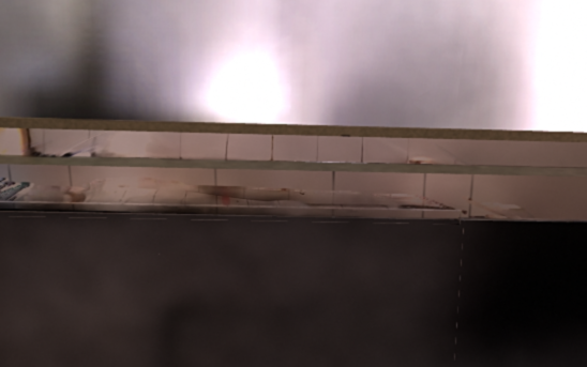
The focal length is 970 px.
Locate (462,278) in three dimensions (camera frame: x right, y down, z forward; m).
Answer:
(0.585, 0.330, 3.344)

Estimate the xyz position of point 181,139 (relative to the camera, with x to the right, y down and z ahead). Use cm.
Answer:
(-36.5, -14.3, 318.4)

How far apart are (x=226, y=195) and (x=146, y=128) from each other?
1.215 feet

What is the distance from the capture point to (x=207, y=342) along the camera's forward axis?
3396 mm

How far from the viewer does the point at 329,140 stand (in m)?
3.21

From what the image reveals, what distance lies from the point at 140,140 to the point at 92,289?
21.35 inches

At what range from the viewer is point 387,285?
3.34 meters

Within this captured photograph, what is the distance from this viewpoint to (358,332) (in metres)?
3.41

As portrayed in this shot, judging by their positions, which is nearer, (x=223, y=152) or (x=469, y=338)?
(x=223, y=152)

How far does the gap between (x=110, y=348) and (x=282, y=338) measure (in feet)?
1.96

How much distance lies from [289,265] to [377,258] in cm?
30.1

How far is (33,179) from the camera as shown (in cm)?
314.3

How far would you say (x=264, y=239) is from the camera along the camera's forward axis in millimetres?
3252

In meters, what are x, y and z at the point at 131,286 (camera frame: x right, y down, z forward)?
(-0.550, 0.349, 3.297)

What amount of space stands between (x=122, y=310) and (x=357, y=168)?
0.94m

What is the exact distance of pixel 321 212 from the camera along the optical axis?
3233 millimetres

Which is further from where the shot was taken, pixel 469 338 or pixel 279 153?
pixel 469 338

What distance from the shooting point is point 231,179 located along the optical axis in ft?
10.41

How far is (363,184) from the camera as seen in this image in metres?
3.20

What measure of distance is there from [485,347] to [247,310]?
0.87 metres
